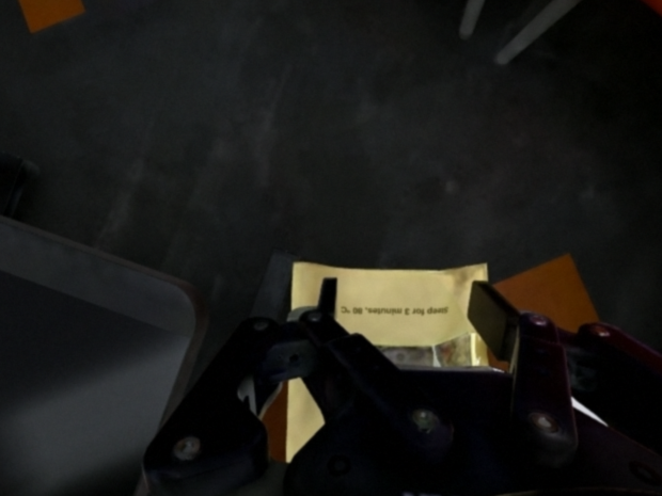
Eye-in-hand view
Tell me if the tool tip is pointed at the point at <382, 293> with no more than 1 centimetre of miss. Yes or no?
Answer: No
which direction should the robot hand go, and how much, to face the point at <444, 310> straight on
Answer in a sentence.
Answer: Lining the jaws up with the point at <444, 310> requires a translation of 4.3 centimetres right and 4.1 centimetres down.
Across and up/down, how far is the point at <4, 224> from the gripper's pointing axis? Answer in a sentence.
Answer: In the tool frame, pointing the fingers straight at the point at <4, 224> calls for a shift of 21.4 centimetres left and 3.2 centimetres up.
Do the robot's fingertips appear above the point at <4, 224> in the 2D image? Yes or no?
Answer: No.
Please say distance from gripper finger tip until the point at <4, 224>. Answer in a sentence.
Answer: The separation between the fingertips and the point at <4, 224> measures 21.7 centimetres.
